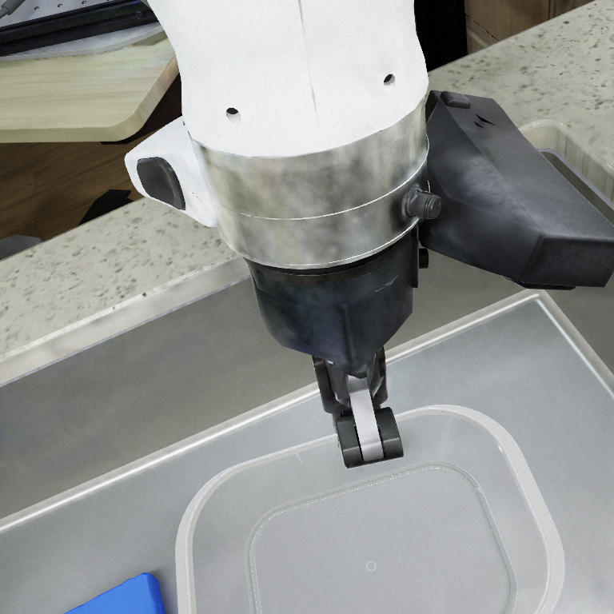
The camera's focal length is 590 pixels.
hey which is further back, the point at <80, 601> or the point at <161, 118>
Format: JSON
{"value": "point at <161, 118>"}
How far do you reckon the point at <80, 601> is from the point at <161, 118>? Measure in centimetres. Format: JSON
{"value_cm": 48.9}
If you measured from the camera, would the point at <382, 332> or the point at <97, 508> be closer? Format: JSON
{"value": "point at <382, 332>"}
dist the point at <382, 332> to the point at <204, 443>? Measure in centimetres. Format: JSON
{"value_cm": 24.2}
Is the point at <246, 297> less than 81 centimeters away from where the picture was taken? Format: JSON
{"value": true}
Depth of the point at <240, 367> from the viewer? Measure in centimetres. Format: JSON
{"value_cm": 40.5}
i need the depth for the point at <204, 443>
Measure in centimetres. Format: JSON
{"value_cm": 44.8}
